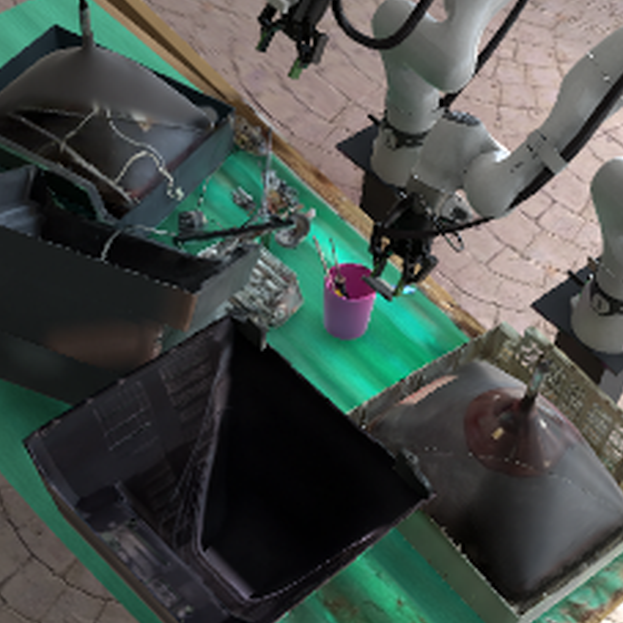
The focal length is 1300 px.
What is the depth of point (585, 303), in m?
2.637
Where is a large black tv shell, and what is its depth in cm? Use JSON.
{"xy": [72, 325], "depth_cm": 220.0}
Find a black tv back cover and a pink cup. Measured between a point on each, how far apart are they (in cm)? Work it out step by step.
Black tv back cover: pixel (256, 509), depth ≈ 232.2 cm
Pink cup: pixel (352, 311), depth ≈ 254.1 cm
Gap in the image plane ≈ 40.5 cm
Depth gap = 254.1 - 232.2 = 21.9 cm
Straight-line distance = sqrt(gap in the image plane^2 + depth gap^2) = sqrt(40.5^2 + 21.9^2) = 46.0 cm
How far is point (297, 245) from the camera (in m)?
2.763
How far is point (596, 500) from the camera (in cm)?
227.9
